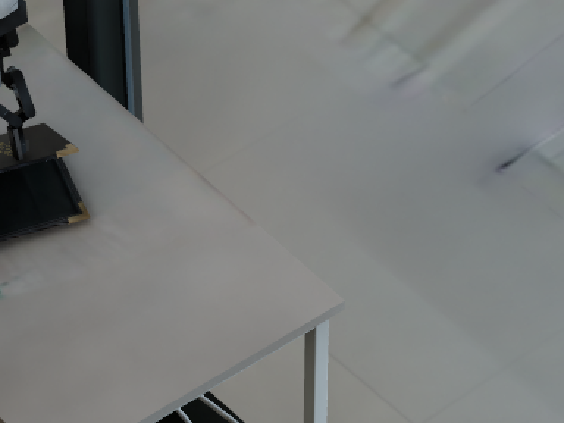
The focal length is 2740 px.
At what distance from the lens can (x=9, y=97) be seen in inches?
130.37

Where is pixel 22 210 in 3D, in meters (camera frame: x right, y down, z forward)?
(-0.299, -0.001, 3.160)

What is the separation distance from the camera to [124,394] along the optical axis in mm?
2967

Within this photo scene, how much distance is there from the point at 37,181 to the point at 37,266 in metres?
0.13

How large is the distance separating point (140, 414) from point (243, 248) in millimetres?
275

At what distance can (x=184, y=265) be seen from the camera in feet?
10.20

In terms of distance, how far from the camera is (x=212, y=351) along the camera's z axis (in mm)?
3013

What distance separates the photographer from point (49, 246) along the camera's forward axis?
3130mm

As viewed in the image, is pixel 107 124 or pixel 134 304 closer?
pixel 134 304

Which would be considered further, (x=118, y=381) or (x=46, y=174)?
(x=46, y=174)

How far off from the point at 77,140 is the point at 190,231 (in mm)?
207

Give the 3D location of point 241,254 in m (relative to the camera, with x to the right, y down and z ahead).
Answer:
(-0.046, 0.049, 3.120)

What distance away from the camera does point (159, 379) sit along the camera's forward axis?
2.98 metres

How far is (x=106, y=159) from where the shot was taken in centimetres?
323.4

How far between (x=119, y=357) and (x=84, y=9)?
576 mm

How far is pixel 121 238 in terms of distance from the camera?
3139 mm
